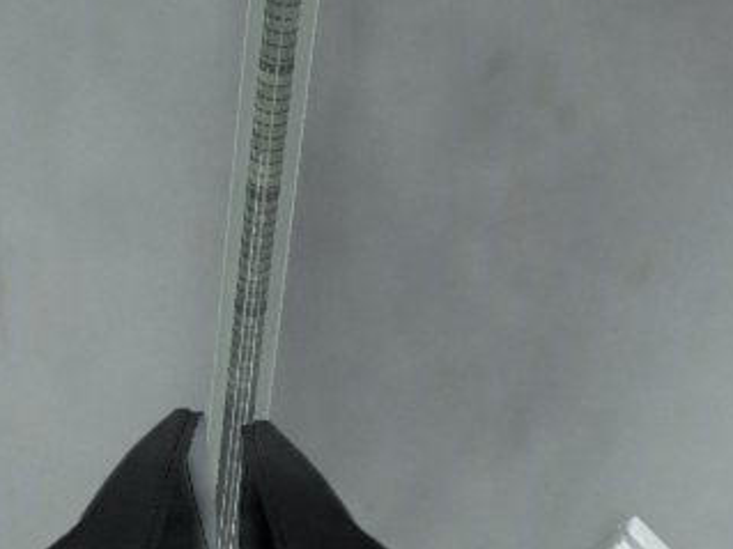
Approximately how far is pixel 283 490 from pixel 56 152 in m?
0.069

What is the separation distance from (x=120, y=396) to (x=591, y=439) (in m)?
0.063

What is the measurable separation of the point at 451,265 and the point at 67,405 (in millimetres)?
53

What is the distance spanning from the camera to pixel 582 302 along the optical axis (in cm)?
19.0

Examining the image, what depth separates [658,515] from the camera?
0.211m

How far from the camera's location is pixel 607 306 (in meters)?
0.191

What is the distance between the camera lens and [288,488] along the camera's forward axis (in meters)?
0.120

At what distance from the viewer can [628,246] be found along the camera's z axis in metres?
0.186

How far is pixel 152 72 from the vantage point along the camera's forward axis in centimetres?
16.9

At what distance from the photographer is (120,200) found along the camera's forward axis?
0.177 metres

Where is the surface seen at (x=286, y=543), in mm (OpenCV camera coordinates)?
(-6, 20, 110)

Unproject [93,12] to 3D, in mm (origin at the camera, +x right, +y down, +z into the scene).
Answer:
(-30, -29, 164)

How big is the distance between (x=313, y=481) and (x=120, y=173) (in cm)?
6.5

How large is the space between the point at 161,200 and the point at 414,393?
0.143 ft

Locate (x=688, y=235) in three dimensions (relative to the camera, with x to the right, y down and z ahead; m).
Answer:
(0.040, -0.005, 0.186)

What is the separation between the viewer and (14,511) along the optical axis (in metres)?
0.202

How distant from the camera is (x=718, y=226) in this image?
186 millimetres
